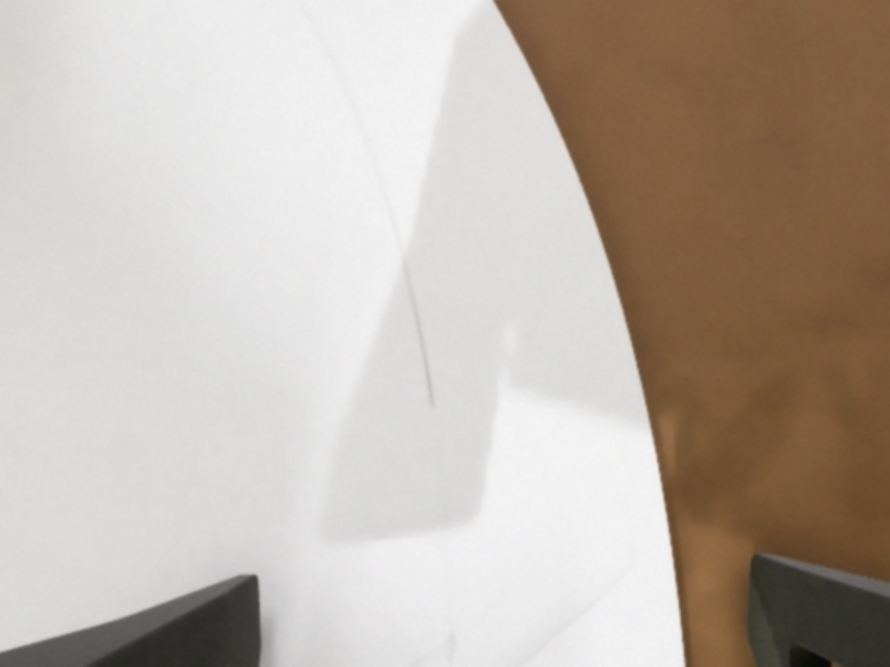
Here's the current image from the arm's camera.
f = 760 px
Point (587, 565): how far in front of the fingers, along the direction the hand points? Use metres. Use a full sentence. The along-axis distance from the fingertips to point (587, 565) works out to 0.006 metres.
In the eye-in-hand camera, how far vertically is point (857, 486) from the gripper's approach line? Use metres. Use a full sentence. Seen from the wrist camera, point (857, 486) sits off the gripper axis vertically, at 0.017 metres up.
point (443, 545) less than 0.03 metres from the end effector fingertips yes
Can you tell how far point (857, 486) is from the camera? Use metres. Use a full sentence. Measured from the camera, point (857, 486) is 0.122 metres away.
Tell me the horizontal and vertical moves to align the end effector with point (587, 565). Use metres. Use a full sentence. The in-plane displacement between the gripper axis and point (587, 565) amounts to 0.014 metres right and 0.003 metres up.
Is point (857, 486) to the gripper's left or to its right? Use a full sentence. Relative to the end effector, point (857, 486) falls on the right.
